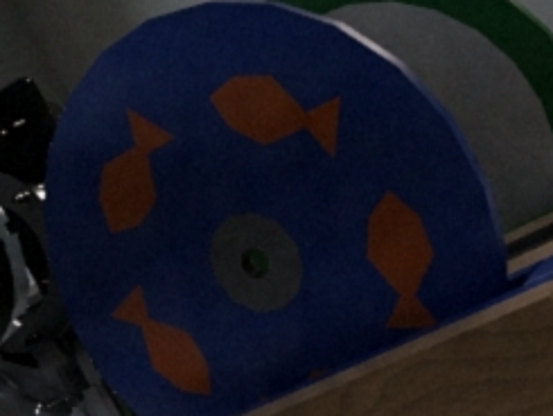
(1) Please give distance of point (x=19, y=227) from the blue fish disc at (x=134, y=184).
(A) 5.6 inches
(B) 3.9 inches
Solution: B
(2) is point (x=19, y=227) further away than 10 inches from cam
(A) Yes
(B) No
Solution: A
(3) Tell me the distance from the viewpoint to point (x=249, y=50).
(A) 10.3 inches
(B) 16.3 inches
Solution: A
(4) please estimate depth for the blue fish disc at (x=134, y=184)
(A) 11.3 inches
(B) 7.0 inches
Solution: A
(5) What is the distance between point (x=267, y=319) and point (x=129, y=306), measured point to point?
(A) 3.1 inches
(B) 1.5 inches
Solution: B
